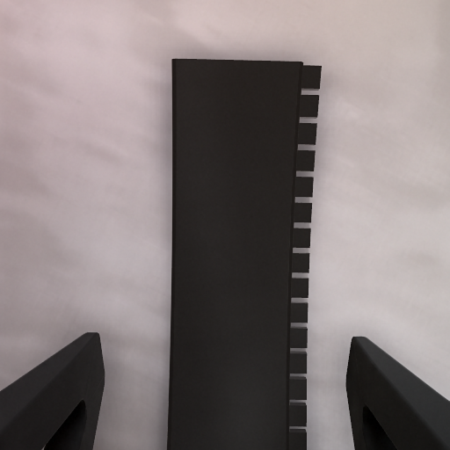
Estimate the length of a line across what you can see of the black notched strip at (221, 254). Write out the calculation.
True span ≈ 3.3 cm
Edge pixels: (171, 254), (309, 255)
Apparent span = √((309 - 171)² + (255 - 254)²) = 138 px
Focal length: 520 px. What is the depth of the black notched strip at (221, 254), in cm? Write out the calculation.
Distance from the camera = focal length · true span / apparent span = 520 · 3.3 / 138 = 12.4 cm
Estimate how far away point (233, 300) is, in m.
0.125
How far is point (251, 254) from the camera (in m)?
0.124
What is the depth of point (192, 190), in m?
0.122
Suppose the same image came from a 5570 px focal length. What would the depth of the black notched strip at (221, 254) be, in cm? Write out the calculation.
Distance from the camera = focal length · true span / apparent span = 5570 · 3.3 / 138 = 133.2 cm
